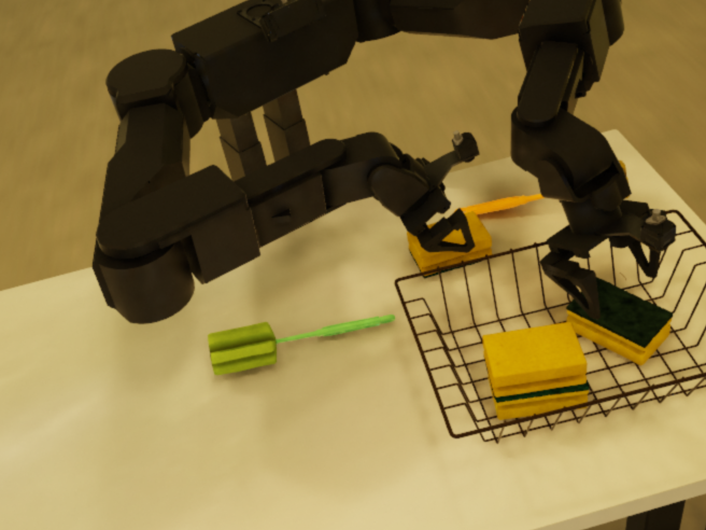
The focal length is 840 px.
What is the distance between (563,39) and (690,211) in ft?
1.128

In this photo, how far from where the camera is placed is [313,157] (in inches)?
39.66

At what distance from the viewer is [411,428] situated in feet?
3.292

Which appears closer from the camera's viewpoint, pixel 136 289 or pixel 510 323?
pixel 136 289

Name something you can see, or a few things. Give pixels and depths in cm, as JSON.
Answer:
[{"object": "green bottle brush", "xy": [248, 343], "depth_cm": 107.8}, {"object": "black wire rack", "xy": [463, 435], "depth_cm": 88.5}]

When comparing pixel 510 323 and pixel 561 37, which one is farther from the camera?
pixel 510 323

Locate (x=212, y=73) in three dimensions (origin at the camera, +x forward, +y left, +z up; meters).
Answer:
(1.188, 0.202, 0.275)

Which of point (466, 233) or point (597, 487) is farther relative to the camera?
point (466, 233)

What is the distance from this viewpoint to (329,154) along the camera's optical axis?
100.9cm

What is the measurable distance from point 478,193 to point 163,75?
1.652 feet

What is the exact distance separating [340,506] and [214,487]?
15.3 centimetres

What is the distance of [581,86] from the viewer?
3.323 feet

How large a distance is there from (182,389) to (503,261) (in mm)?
471

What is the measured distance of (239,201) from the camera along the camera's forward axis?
0.931m

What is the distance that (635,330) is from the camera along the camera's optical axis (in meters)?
1.009

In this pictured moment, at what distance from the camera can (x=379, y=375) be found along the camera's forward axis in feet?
3.501

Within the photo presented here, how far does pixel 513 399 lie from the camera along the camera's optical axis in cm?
96.6

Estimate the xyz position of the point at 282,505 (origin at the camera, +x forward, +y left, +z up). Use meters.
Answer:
(0.951, 0.080, -0.270)
